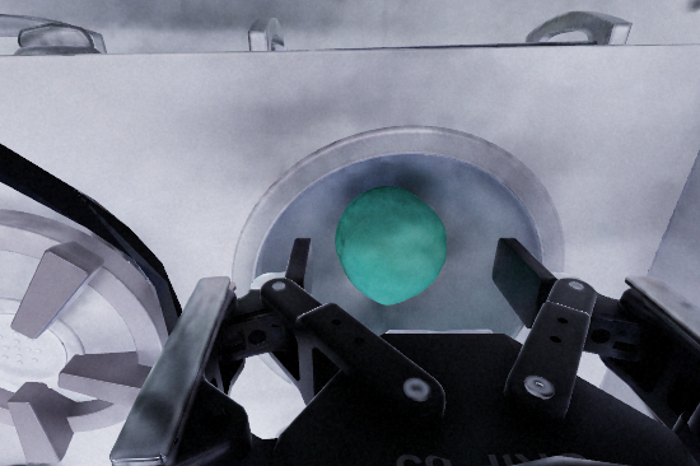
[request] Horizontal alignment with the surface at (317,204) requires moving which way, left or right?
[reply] left
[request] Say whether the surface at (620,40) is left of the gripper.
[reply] no
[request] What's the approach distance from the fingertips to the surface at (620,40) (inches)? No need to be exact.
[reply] 5 in
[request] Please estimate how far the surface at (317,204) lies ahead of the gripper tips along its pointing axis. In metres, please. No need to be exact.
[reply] 0.04 m
